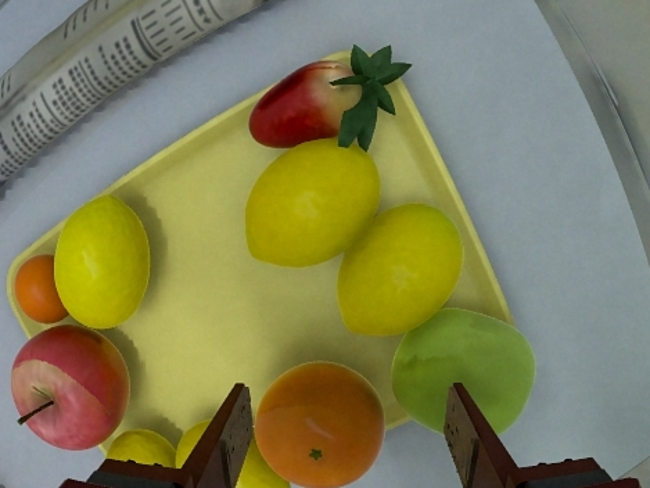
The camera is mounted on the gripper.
Q1. Tell me how to nudge the arm so it's aiming right at the red strawberry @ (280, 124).
A1. 0.034m to the left, 0.116m up

Q2. The yellow lemon @ (423, 237) - right of the hand or not?
A2. yes

Q3. Straight-line distance, gripper fingertips to the red apple?
A3. approx. 0.163m

Q4. What horizontal-and-vertical displacement aligns the gripper with the orange @ (337, 438)?
A4. 0.006m to the left, 0.042m down

Q5. Calculate the tool-frame translation, excluding approach, that aligns the gripper with the spot at (36, 287).
A5. 0.189m to the left, 0.031m up

